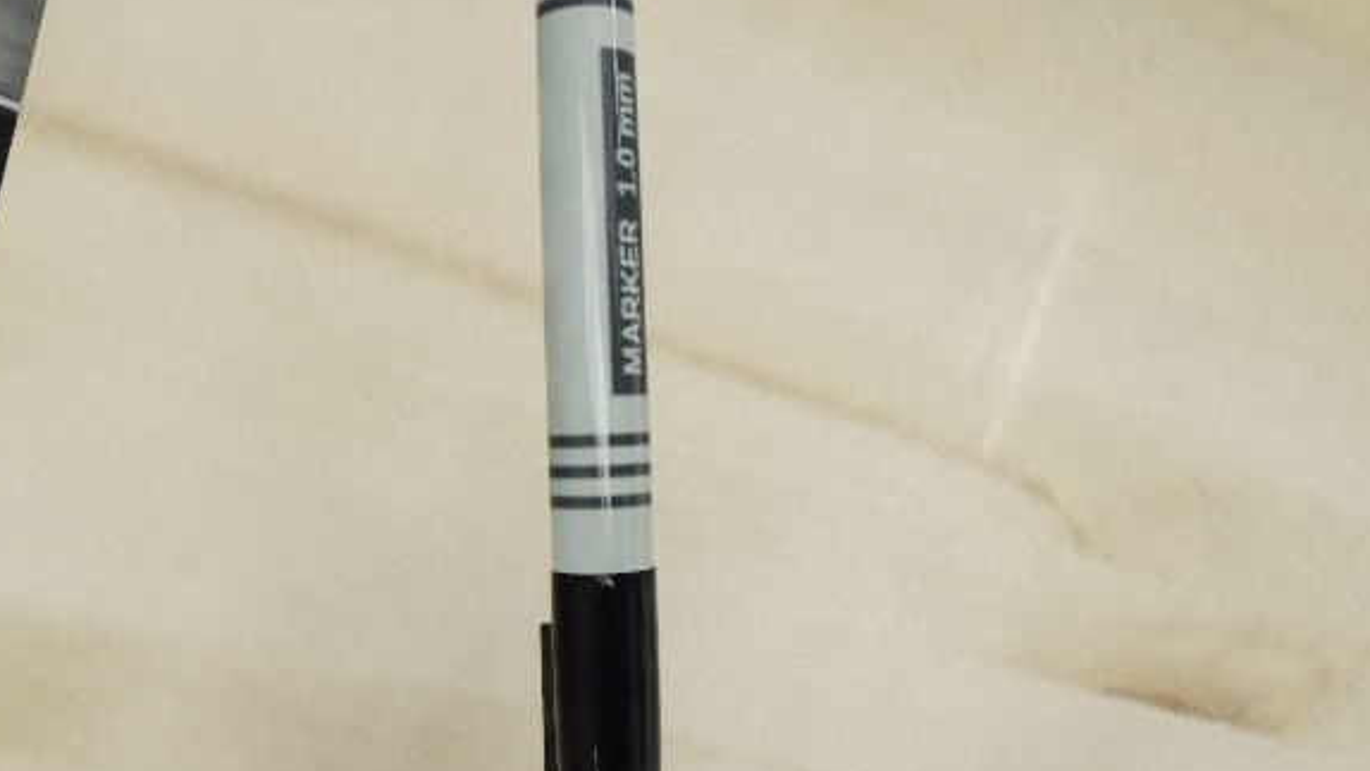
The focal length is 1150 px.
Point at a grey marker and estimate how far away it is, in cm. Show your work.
Position in the image: (585, 113)
Edges: (539, 183), (641, 180)
Size in pixels = sqrt((641 - 539)^2 + (183 - 180)^2) = 102 px
Real size: about 1.2 cm
Distance from the camera = focal length * real size / size in pixels = 1150 * 1.2 / 102 = 13.5 cm
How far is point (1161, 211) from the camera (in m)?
0.34
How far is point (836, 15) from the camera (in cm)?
28.9
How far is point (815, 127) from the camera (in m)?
0.29
